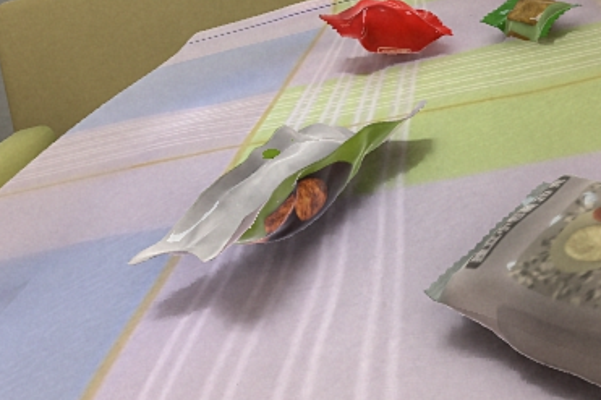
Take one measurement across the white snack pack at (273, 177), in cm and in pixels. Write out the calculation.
Real size ≈ 2.9 cm
Edges: (251, 151), (311, 223)
Size in pixels = √((311 − 251)² + (223 − 151)²) = 94 px
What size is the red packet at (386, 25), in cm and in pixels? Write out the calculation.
Real size ≈ 5.8 cm
Edges: (332, 25), (447, 25)
Size in pixels = 447 − 332 = 115 px
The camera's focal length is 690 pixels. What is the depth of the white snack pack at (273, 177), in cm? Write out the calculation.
Distance from the camera = focal length × real size ÷ size in pixels = 690 × 2.9 ÷ 94 = 21.3 cm
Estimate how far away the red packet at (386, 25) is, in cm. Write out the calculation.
Distance from the camera = focal length × real size ÷ size in pixels = 690 × 5.8 ÷ 115 = 34.8 cm
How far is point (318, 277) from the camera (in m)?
0.185
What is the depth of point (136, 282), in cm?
20.5
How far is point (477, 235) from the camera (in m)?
0.181
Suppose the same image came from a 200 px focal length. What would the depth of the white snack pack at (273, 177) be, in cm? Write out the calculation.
Distance from the camera = focal length × real size ÷ size in pixels = 200 × 2.9 ÷ 94 = 6.2 cm
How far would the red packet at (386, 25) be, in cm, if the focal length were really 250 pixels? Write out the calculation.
Distance from the camera = focal length × real size ÷ size in pixels = 250 × 5.8 ÷ 115 = 12.6 cm
